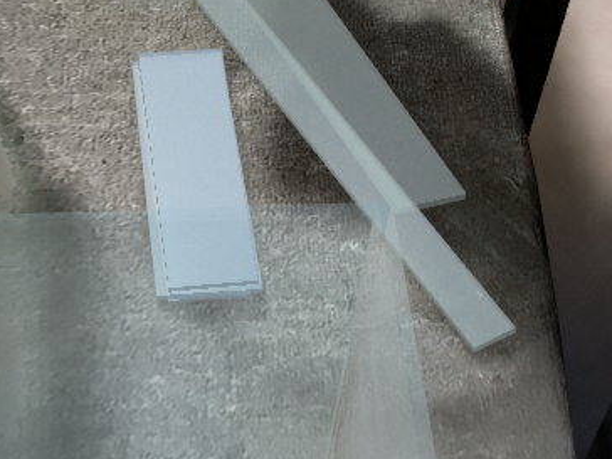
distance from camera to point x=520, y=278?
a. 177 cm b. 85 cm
b
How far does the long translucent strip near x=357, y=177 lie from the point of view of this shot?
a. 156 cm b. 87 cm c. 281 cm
b
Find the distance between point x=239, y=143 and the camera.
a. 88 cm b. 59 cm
a
